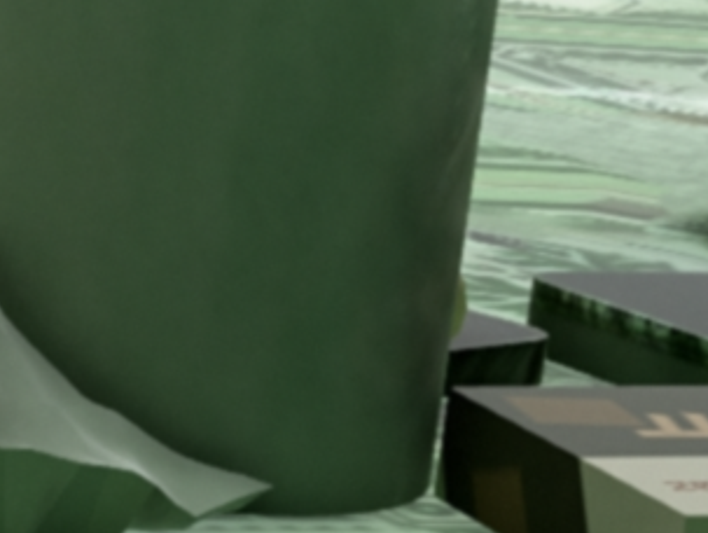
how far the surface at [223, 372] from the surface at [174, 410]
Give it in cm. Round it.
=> 1
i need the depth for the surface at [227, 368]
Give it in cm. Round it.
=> 94
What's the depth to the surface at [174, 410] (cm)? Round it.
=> 94
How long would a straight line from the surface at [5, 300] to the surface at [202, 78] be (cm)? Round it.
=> 6
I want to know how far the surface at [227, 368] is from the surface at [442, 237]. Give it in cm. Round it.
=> 5
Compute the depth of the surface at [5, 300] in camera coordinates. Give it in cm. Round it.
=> 95
